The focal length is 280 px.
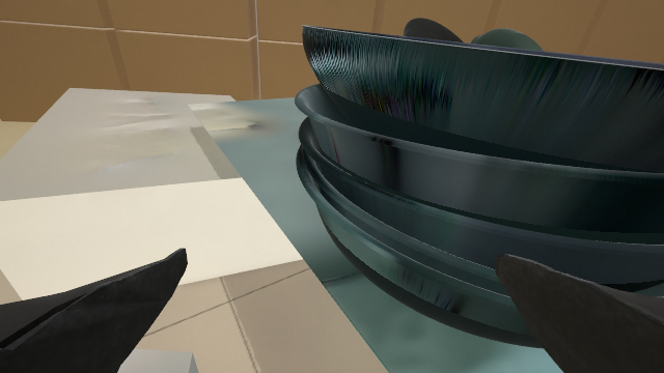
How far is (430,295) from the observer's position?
0.518 ft

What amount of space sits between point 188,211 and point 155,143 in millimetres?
212

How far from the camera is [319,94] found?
0.276 m

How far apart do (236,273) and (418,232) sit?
0.545m

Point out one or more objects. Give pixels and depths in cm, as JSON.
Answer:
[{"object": "wok", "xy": [492, 310], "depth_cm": 14.2}]

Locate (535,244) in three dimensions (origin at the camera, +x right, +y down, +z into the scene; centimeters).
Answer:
(8.9, 2.5, 12.2)

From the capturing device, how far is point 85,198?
42.7cm

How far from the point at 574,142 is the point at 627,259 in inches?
2.55

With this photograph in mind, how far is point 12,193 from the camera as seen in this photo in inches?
16.10

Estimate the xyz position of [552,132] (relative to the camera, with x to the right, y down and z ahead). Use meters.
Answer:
(0.079, -0.019, 0.100)

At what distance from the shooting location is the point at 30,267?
17.66 inches

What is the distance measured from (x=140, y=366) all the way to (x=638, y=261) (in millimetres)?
420

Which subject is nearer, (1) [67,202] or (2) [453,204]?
(2) [453,204]

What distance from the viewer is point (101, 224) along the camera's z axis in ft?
1.491

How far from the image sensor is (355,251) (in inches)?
7.36

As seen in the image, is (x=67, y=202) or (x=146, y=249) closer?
(x=67, y=202)

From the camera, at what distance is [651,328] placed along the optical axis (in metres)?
0.039

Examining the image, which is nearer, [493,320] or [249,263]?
[493,320]
